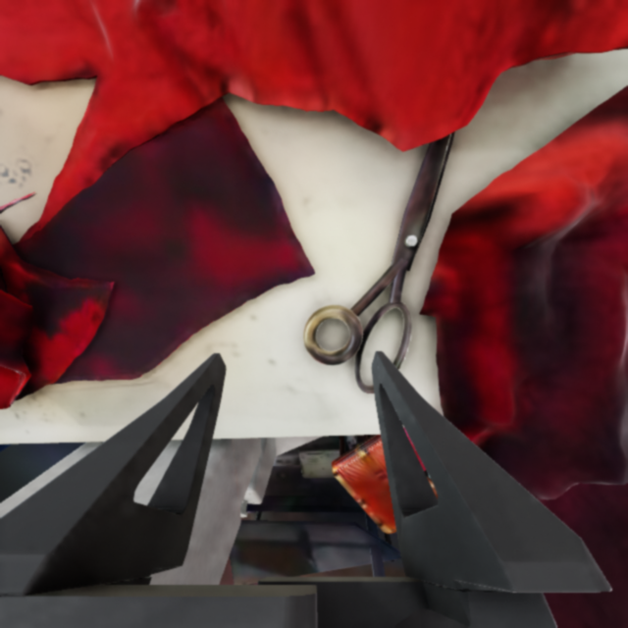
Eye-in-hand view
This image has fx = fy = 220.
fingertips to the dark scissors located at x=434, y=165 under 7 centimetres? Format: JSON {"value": false}
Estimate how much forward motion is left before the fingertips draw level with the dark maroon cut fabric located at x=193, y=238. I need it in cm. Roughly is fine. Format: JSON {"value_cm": 12}
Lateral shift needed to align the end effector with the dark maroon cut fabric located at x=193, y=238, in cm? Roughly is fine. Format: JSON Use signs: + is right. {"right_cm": -10}
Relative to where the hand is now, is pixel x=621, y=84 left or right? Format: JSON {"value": "right"}
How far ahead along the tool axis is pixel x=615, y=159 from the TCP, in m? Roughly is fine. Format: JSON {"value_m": 0.07}
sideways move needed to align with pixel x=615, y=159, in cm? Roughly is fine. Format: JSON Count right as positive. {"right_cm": 17}
